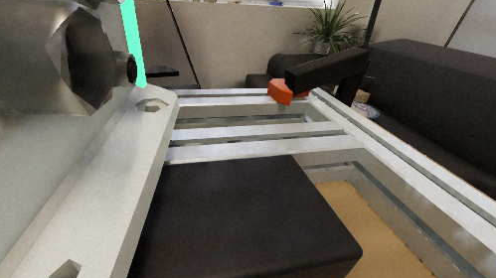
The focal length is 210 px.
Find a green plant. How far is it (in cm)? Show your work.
Pixel: (321, 48)
Edge pixels: (325, 2), (327, 53)
Span in pixels = √((327 − 325)² + (53 − 2)²) = 51 px
True span ≈ 31.6 cm
Distance = focal length × true span ÷ span in pixels = 210 × 31.6 ÷ 51 = 130.1 cm
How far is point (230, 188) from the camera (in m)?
0.104
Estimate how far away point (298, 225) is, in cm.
8.9
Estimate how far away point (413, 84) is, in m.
1.031
